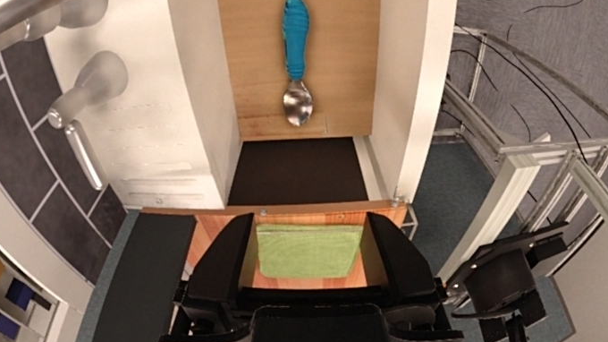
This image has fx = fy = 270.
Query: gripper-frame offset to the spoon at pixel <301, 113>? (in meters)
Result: 0.004 m left, 0.011 m down and 0.192 m forward.
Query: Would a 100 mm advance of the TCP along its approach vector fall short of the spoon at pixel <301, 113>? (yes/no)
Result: Yes.
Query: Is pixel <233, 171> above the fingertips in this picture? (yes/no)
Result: Yes.
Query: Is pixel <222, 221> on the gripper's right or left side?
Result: Left.
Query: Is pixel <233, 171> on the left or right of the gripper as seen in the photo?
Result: Left.
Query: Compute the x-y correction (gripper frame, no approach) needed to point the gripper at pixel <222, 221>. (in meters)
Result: 0.081 m left and 0.085 m down.
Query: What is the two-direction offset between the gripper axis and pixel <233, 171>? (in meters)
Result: 0.079 m left and 0.063 m down.
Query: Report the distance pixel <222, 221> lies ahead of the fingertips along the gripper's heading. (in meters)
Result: 0.094 m.
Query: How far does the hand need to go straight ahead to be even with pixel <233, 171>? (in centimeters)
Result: 15.2 cm.
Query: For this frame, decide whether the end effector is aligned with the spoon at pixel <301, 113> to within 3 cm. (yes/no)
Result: Yes.
